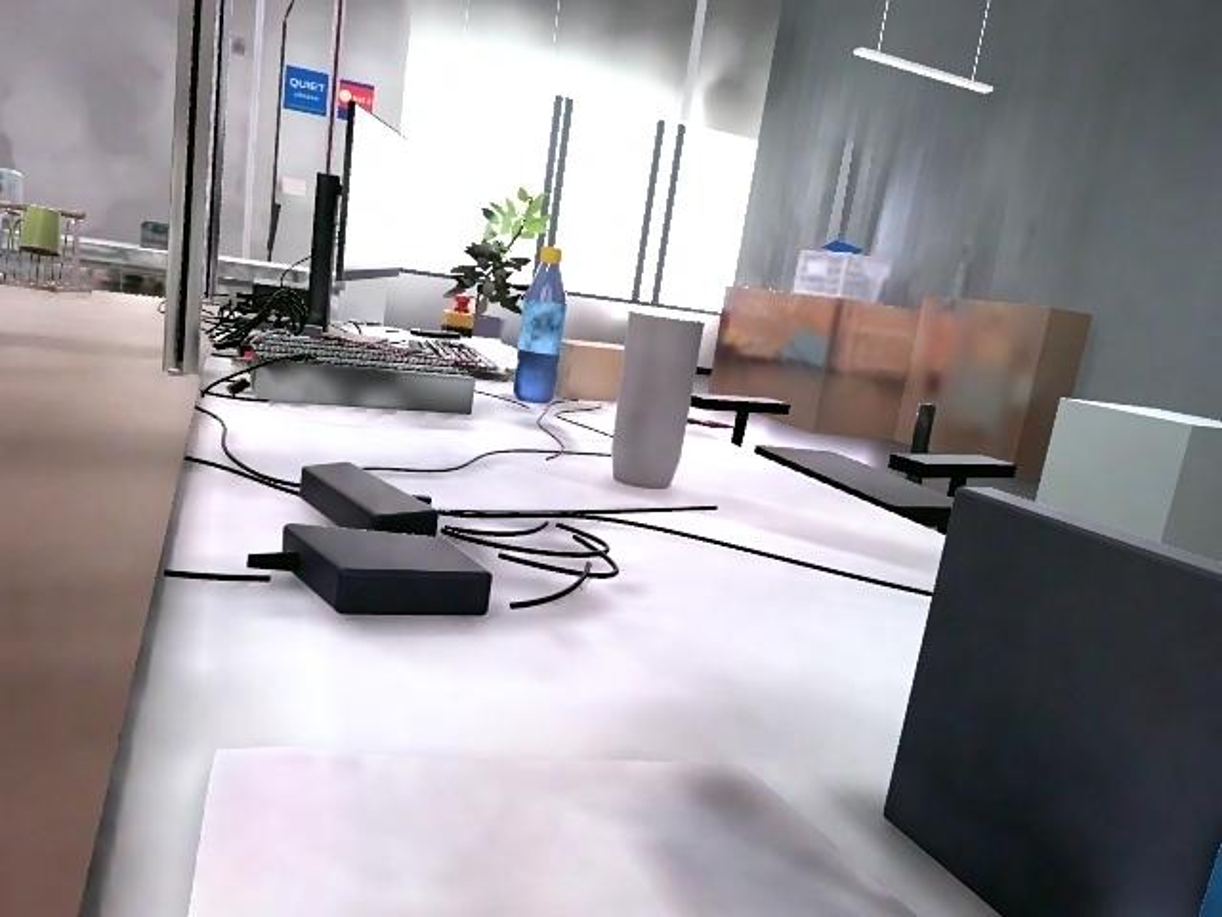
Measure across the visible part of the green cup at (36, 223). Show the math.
Physical span ~ 10.5 cm
Edges: (36, 206), (36, 254)
Span in the image = 254 - 206 = 48 px
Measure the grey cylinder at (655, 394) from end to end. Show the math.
Physical span ~ 17.0 cm
Edges: (642, 486), (667, 315)
Span in the image = sqrt((667 - 642)**2 + (486 - 315)**2) = 173 px
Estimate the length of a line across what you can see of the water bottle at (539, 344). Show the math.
Physical span ~ 23.6 cm
Edges: (532, 402), (552, 246)
Span in the image = sqrt((552 - 532)**2 + (402 - 246)**2) = 157 px
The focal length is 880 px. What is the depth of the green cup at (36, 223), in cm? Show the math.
Depth = focal length * physical span / span in the image = 880 * 10.5 / 48 = 192.5 cm
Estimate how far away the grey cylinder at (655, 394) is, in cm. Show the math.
Depth = focal length * physical span / span in the image = 880 * 17.0 / 173 = 86.5 cm
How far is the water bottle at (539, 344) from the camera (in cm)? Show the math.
Depth = focal length * physical span / span in the image = 880 * 23.6 / 157 = 132.3 cm
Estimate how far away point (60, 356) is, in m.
1.10
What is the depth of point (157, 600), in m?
0.46
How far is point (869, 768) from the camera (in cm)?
39.0
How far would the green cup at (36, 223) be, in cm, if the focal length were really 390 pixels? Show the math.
Depth = focal length * physical span / span in the image = 390 * 10.5 / 48 = 85.3 cm
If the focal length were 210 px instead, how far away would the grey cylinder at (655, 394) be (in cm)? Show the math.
Depth = focal length * physical span / span in the image = 210 * 17.0 / 173 = 20.6 cm
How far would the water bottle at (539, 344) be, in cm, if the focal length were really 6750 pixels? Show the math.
Depth = focal length * physical span / span in the image = 6750 * 23.6 / 157 = 1014.6 cm
